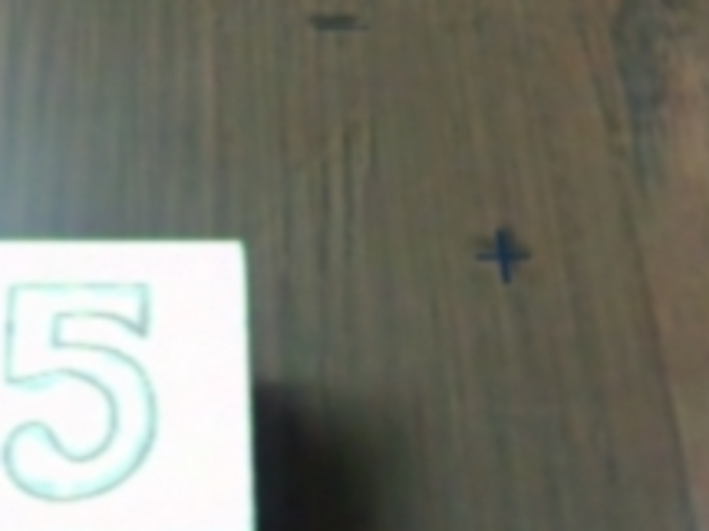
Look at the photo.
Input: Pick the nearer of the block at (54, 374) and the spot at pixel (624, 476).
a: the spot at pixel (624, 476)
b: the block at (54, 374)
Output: b
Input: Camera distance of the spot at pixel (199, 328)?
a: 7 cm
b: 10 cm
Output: b
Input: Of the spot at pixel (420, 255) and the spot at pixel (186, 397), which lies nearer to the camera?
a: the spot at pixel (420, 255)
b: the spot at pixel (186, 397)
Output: b
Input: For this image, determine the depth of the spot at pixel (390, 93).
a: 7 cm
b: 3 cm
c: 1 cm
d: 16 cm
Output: d
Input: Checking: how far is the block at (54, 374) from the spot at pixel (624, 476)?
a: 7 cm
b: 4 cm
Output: a
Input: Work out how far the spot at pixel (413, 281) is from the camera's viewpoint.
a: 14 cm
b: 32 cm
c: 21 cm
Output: a
